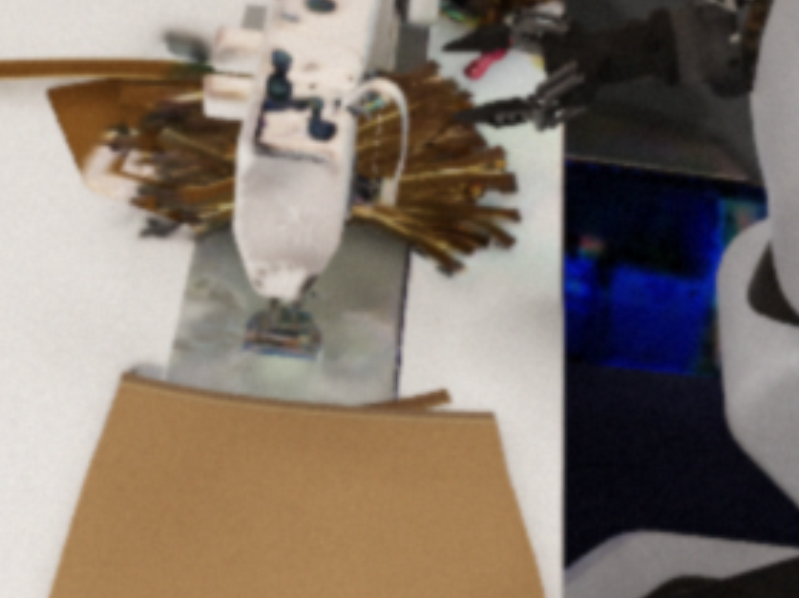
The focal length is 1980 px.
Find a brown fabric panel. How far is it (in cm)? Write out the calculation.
Position in the image: (224, 565)
Endpoints: (60, 553), (534, 553)
Apparent size = 534 − 60 = 474 px
Actual size ≈ 33.2 cm
Distance from the camera = focal length × actual size ÷ apparent size = 1980 × 33.2 ÷ 474 = 138.7 cm
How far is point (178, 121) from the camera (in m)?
1.74
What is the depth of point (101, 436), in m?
1.45
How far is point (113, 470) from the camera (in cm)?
142.3
